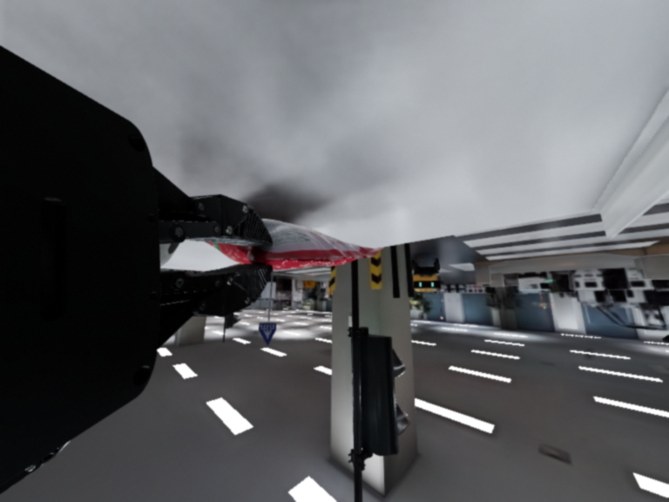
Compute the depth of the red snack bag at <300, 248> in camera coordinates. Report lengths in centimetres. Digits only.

20.4

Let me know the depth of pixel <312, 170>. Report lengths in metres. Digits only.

0.223

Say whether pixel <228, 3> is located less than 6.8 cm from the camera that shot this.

No.

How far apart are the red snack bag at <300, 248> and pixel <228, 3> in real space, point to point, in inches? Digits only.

6.1

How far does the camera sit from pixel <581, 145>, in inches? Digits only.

7.3

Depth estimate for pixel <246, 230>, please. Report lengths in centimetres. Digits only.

14.9

